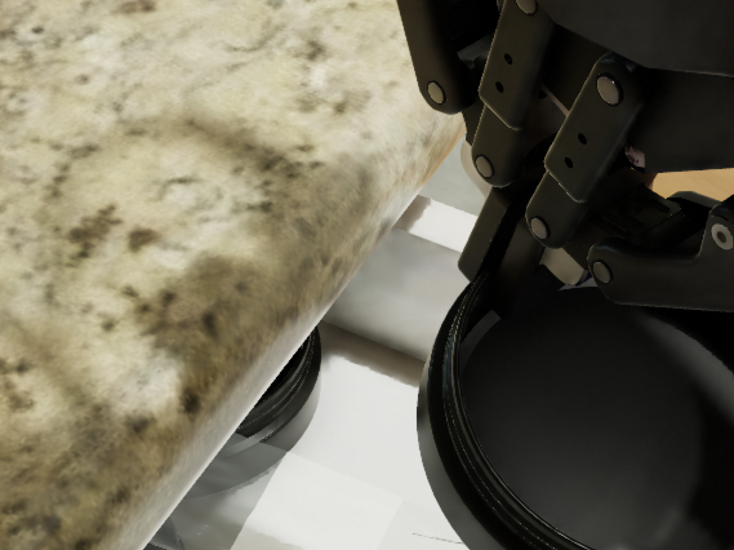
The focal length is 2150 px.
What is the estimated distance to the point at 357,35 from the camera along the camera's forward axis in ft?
1.955

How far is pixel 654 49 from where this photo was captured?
1.217 feet

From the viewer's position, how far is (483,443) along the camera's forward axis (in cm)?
49.2

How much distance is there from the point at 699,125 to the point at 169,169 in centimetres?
19.0

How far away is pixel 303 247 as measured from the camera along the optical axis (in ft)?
1.774

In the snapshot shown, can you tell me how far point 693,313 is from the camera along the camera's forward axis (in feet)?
1.707

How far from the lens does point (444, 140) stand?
59.5 cm

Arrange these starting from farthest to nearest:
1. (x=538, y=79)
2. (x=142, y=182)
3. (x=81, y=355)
(x=142, y=182)
(x=81, y=355)
(x=538, y=79)

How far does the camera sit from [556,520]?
1.591ft

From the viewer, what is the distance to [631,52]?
1.226 ft

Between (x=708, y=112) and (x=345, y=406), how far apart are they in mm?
283

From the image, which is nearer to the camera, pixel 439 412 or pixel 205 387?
pixel 439 412

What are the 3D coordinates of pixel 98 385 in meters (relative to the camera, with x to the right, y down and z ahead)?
(-0.063, 0.026, 0.501)

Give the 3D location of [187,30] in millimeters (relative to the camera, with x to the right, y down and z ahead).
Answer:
(-50, -68, 597)

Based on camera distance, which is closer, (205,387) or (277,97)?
(205,387)

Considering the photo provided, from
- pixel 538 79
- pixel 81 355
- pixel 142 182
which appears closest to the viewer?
pixel 538 79

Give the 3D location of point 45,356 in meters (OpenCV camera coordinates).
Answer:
(-0.076, 0.019, 0.507)

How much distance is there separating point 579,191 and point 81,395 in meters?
0.135

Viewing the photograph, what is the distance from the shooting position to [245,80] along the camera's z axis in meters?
0.581

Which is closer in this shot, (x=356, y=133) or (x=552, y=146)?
(x=552, y=146)

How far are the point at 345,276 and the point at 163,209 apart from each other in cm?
5.2

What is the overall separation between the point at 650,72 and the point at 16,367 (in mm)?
179

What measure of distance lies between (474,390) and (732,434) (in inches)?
2.44
